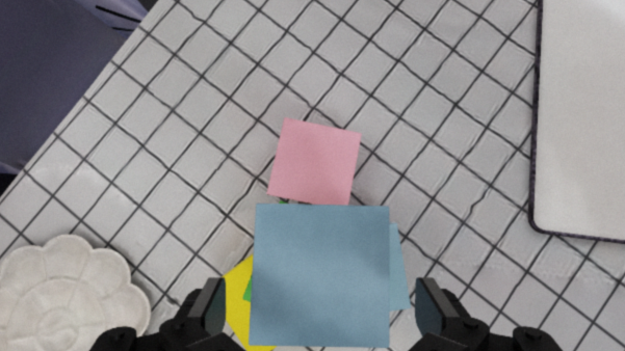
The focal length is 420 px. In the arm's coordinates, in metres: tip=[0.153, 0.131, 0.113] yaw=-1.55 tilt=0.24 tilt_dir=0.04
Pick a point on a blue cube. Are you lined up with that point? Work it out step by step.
Blue cube: pixel (321, 282)
Where the gripper would land: (319, 283)
Offset right in the picture ≈ 0.001 m
Offset up in the picture ≈ 0.000 m
Picture right, in the arm's axes = (cos(yaw), sin(yaw)) = (cos(-1.55), sin(-1.55)) = (0.021, -1.000)
Picture up, in the arm's axes = (-sin(yaw), cos(yaw)) = (1.000, 0.021)
Move = offset right × picture right + offset up × picture up = 0.001 × (0.021, -1.000) + 0.000 × (1.000, 0.021) = (0.000, -0.001) m
Target = tip + move = (0.153, 0.131) + (0.000, -0.001) = (0.153, 0.130) m
Length of the move = √(0.000² + (-0.001)²) = 0.001 m
Lined up (within 0.02 m)? 0.001 < 0.02, so yes
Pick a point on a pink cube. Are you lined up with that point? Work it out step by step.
Pink cube: pixel (302, 160)
Where the gripper would land: (319, 283)
Offset right in the picture ≈ -0.011 m
Offset up in the picture ≈ 0.075 m
Picture right, in the arm's axes = (cos(yaw), sin(yaw)) = (cos(-1.55), sin(-1.55)) = (0.021, -1.000)
Picture up, in the arm's axes = (-sin(yaw), cos(yaw)) = (1.000, 0.021)
Move = offset right × picture right + offset up × picture up = -0.011 × (0.021, -1.000) + 0.075 × (1.000, 0.021) = (0.075, 0.013) m
Target = tip + move = (0.153, 0.131) + (0.075, 0.013) = (0.228, 0.144) m
Length of the move = √(0.075² + 0.013²) = 0.076 m
Lined up (within 0.02 m)? 0.076 ≥ 0.02, so no
